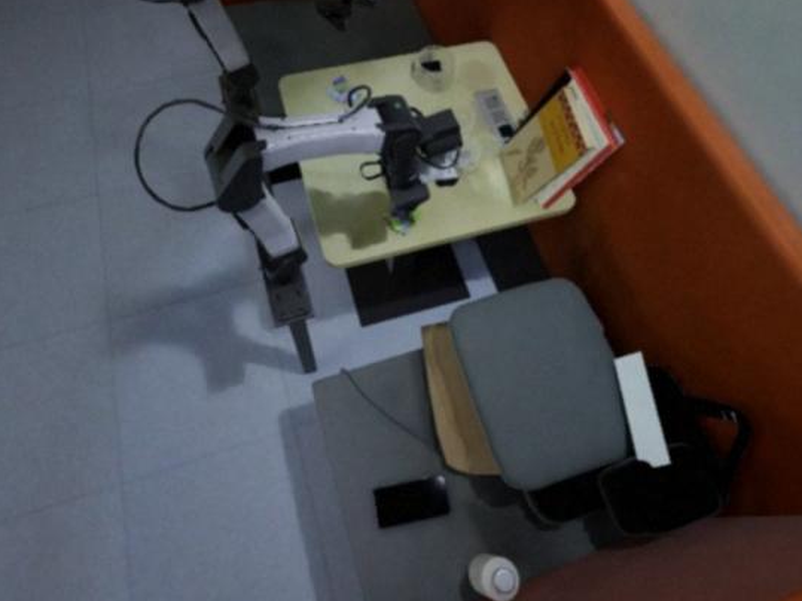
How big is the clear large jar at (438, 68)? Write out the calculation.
True size ≈ 9.7 cm
Edges: (415, 64), (453, 72)
Size in pixels = sqrt((453 - 415)^2 + (72 - 64)^2) = 39 px
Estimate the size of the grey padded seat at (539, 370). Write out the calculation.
True size ≈ 38.9 cm
Edges: (511, 288), (576, 474)
Size in pixels = sqrt((576 - 511)^2 + (474 - 288)^2) = 197 px
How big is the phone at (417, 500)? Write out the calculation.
True size ≈ 16.2 cm
Edges: (375, 509), (447, 494)
Size in pixels = sqrt((447 - 375)^2 + (509 - 494)^2) = 74 px
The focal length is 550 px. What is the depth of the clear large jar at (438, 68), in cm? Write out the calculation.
Depth = focal length * true size / size in pixels = 550 * 9.7 / 39 = 136.8 cm
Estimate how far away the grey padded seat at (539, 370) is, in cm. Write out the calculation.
Depth = focal length * true size / size in pixels = 550 * 38.9 / 197 = 108.6 cm
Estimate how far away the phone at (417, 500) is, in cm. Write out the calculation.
Depth = focal length * true size / size in pixels = 550 * 16.2 / 74 = 120.4 cm
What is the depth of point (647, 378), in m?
1.134
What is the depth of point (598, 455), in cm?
107.3
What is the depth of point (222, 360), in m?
1.771
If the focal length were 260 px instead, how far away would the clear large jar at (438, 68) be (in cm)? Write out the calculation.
Depth = focal length * true size / size in pixels = 260 * 9.7 / 39 = 64.7 cm
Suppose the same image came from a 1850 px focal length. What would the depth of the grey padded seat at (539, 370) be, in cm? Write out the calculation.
Depth = focal length * true size / size in pixels = 1850 * 38.9 / 197 = 365.3 cm
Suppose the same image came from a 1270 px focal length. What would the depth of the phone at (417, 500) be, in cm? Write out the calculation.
Depth = focal length * true size / size in pixels = 1270 * 16.2 / 74 = 278.0 cm
